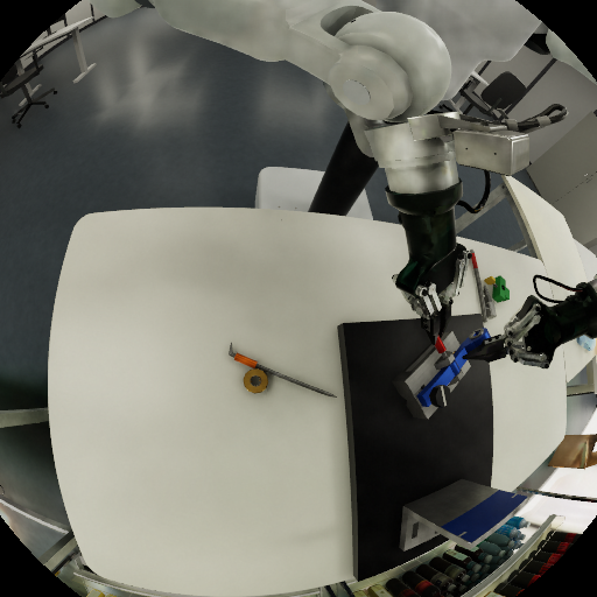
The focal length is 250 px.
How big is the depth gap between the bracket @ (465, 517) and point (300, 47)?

Approx. 5.9 centimeters.

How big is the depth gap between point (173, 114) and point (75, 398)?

Approx. 108.4 centimeters.

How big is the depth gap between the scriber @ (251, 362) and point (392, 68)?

Approx. 17.9 centimeters.

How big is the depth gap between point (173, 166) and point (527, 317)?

Approx. 96.8 centimeters.

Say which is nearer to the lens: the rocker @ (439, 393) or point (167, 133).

The rocker @ (439, 393).

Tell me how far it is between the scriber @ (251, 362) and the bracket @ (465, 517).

Approx. 33.2 centimeters.

